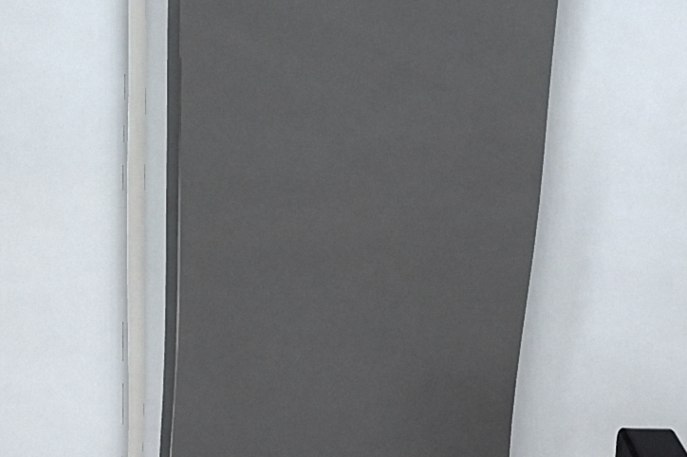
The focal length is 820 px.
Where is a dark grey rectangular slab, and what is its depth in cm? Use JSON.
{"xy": [280, 68], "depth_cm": 18.1}
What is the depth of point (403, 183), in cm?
18.6
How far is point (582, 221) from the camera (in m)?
0.212
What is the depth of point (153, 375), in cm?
20.2
